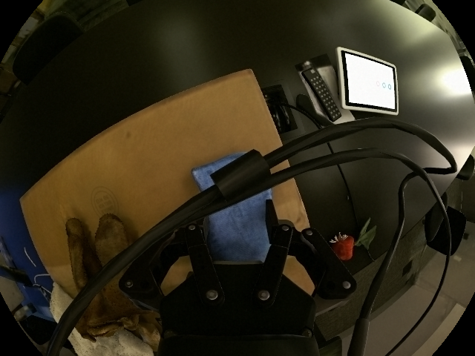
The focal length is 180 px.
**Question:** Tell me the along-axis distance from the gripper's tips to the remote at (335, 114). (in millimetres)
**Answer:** 329

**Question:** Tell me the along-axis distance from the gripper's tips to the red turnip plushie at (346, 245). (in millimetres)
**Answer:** 146

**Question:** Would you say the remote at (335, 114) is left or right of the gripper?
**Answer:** right

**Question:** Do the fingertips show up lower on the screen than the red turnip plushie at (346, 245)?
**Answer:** no

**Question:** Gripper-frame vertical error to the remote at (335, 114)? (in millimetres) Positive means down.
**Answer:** -60

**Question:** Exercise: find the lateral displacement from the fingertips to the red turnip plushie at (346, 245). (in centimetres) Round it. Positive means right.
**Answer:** 31

